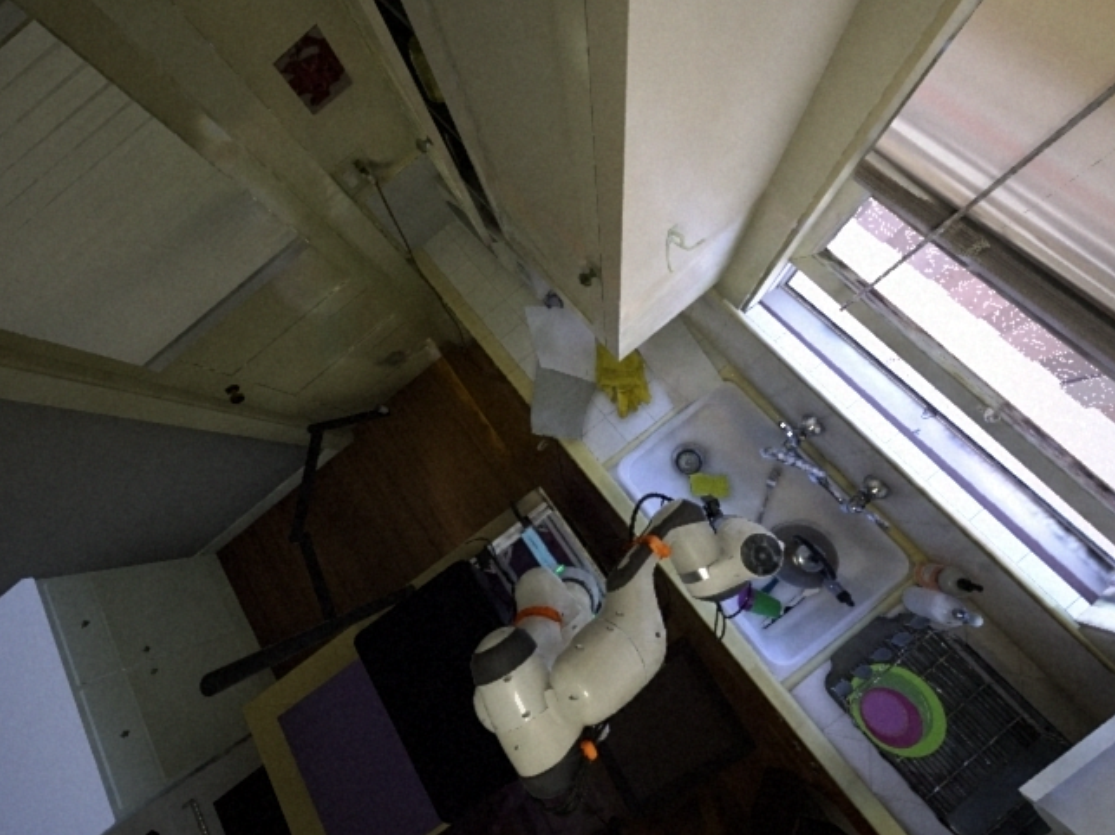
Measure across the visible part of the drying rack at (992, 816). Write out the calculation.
Actual size ≈ 33.4 cm
Edge pixels: (902, 781), (1004, 679)
Size in pixels = √((1004 − 902)² + (781 − 679)²) = 144 px
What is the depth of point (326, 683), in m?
1.429
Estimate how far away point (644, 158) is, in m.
0.472
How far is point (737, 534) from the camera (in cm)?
78.9
